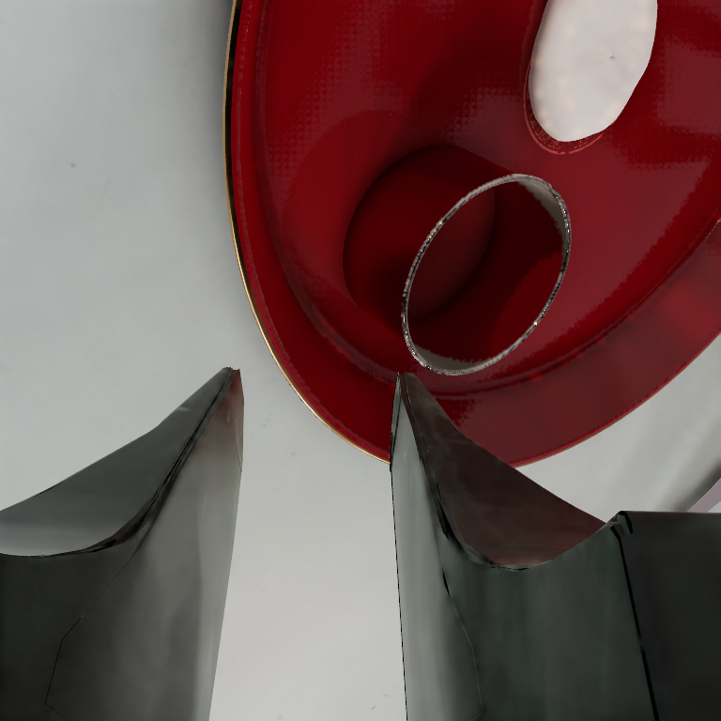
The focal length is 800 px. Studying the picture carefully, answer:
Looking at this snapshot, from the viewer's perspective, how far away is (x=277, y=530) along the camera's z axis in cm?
31.5

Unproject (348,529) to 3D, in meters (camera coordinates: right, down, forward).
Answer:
(-0.005, 0.072, 0.341)

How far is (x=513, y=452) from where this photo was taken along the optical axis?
329 mm

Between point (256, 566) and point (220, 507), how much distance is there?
0.204 metres

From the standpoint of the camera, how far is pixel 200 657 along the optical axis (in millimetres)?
108

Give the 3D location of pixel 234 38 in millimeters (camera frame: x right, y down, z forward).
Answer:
(-28, -70, 176)

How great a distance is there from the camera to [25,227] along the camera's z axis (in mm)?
203

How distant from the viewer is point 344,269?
263 millimetres

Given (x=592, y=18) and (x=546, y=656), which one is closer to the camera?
(x=546, y=656)

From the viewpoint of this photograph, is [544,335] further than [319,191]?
Yes

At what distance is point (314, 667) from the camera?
37.8 cm

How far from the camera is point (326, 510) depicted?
326mm

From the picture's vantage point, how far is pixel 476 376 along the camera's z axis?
332 millimetres

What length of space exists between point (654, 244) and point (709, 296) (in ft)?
0.132

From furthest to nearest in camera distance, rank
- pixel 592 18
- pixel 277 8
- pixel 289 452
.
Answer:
pixel 289 452 → pixel 592 18 → pixel 277 8

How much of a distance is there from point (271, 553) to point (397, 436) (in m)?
0.202

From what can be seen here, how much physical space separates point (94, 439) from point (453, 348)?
0.122 metres
